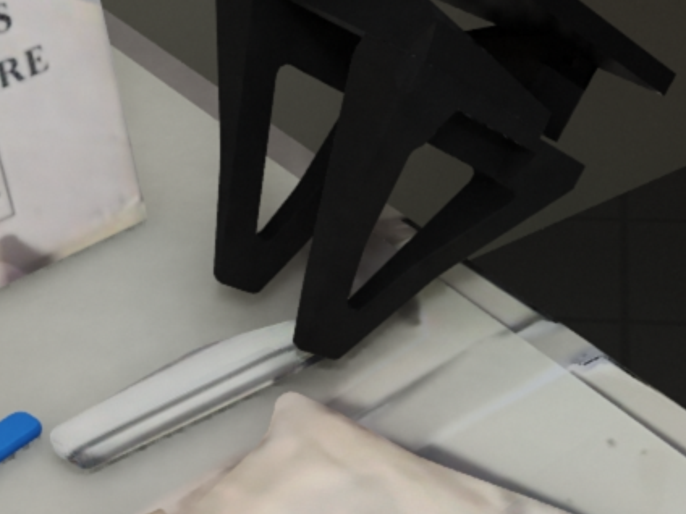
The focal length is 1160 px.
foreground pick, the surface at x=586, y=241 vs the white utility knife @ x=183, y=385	The white utility knife @ x=183, y=385
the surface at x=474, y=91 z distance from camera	25.5 cm
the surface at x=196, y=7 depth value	154.5 cm
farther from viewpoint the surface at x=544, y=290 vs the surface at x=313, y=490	The surface at x=544, y=290
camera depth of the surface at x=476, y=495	24.3 cm
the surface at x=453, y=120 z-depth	26.6 cm
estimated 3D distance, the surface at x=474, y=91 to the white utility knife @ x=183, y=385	10.5 cm
